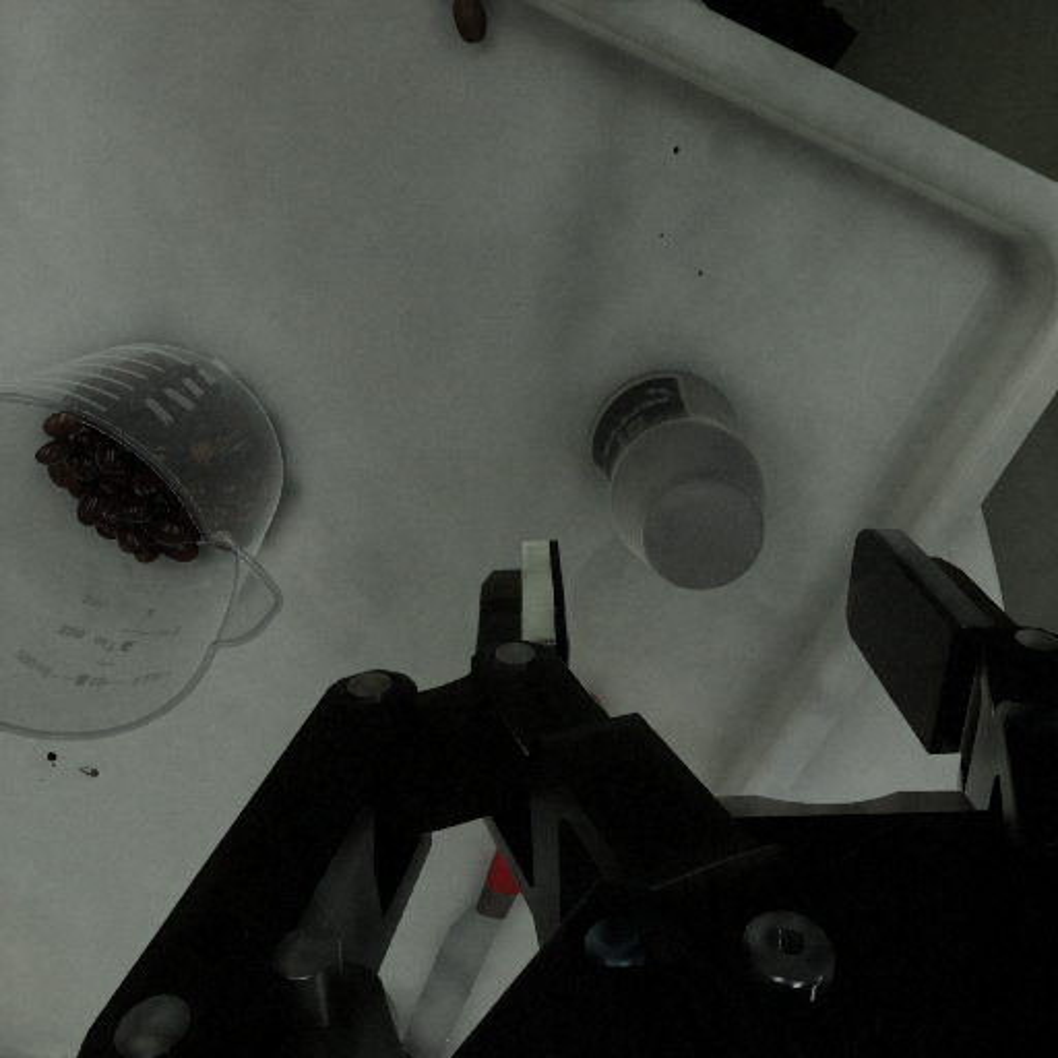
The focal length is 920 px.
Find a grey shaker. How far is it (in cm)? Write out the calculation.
Position in the image: (695, 461)
Opposite edges: (611, 511), (749, 450)
Apparent span = sqrt((749 - 611)^2 + (511 - 450)^2) = 151 px
Real span: about 3.6 cm
Distance = focal length * real span / apparent span = 920 * 3.6 / 151 = 21.9 cm
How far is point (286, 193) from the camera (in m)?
0.243
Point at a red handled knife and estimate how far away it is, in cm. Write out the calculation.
Position in the image: (463, 957)
Opposite edges: (441, 946), (483, 966)
Apparent span = sqrt((483 - 441)^2 + (966 - 946)^2) = 47 px
Real span: about 1.7 cm
Distance = focal length * real span / apparent span = 920 * 1.7 / 47 = 33.3 cm
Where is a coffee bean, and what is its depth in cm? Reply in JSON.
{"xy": [478, 21], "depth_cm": 22.3}
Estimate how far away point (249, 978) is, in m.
0.076
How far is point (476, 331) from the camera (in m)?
0.258
